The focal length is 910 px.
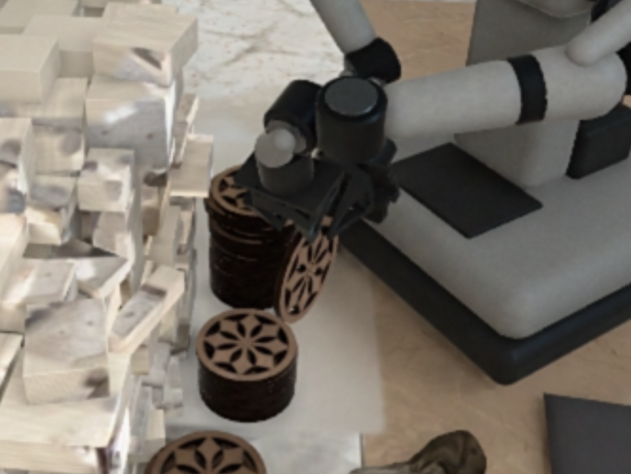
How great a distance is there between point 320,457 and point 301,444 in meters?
0.032

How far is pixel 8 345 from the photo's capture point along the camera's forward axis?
0.828m

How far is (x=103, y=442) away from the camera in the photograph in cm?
74.7

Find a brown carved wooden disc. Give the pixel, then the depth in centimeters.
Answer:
[299,252], 104.9 centimeters

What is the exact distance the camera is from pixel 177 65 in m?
1.006

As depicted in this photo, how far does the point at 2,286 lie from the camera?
827mm

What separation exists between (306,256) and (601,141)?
565 millimetres

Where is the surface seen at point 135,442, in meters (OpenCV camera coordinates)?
(-0.214, 0.242, 1.091)

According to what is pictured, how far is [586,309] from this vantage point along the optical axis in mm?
1311

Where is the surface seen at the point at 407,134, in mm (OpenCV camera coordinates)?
(82, -93, 822)

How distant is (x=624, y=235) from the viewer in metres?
1.310

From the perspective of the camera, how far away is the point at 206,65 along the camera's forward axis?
2.050 metres

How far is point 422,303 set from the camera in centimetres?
133.9

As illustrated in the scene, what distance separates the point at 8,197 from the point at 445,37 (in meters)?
1.554
